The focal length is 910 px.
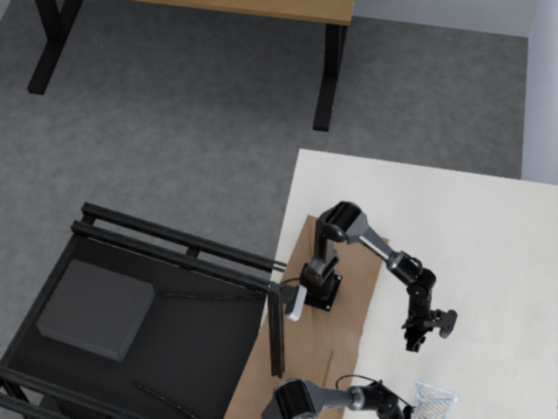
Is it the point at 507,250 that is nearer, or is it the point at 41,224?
the point at 507,250

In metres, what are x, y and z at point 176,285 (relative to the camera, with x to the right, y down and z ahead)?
(-0.307, 0.226, 2.719)

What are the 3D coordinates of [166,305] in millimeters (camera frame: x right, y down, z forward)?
(-334, 282, 2682)

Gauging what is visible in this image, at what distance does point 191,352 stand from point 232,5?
139.9 centimetres

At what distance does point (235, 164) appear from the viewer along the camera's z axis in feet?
12.695

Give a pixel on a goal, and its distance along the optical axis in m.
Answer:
(449, 408), 2.320 m

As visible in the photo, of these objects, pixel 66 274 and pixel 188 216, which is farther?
pixel 188 216

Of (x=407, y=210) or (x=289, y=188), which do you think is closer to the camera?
(x=407, y=210)

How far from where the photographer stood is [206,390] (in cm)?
253.2

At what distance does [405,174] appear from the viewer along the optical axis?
290.7 centimetres

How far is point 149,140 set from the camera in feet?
12.957

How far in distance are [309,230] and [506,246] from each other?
23.51 inches

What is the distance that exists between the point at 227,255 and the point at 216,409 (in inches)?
19.02

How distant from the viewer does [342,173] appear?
2.913 meters

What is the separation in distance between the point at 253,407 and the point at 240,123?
5.837 feet

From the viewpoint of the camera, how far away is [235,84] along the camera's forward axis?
4120 mm

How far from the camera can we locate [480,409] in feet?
8.098

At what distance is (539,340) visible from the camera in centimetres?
258.0
